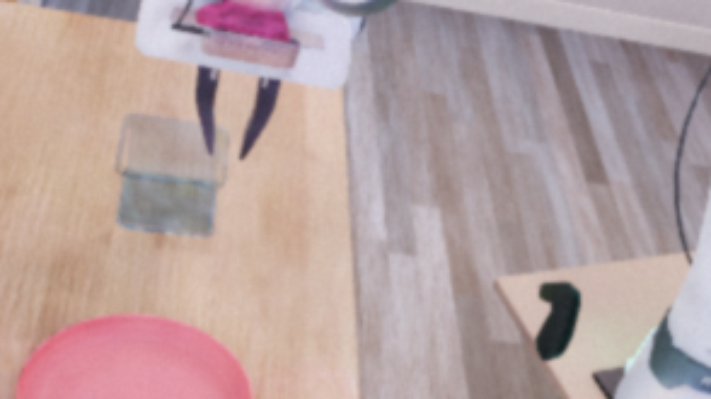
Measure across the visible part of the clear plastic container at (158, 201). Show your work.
Physical size ≈ 12.4 cm
Edges: (162, 231), (178, 118)
Size in the image = √((178 - 162)² + (231 - 118)²) = 114 px
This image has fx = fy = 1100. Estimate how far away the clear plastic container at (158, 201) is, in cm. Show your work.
Distance from the camera = focal length · physical size / size in the image = 1100 · 12.4 / 114 = 119.6 cm
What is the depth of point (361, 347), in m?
2.42
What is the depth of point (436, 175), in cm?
295.9
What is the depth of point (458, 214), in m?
2.86
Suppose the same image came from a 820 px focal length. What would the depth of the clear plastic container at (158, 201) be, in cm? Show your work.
Distance from the camera = focal length · physical size / size in the image = 820 · 12.4 / 114 = 89.2 cm
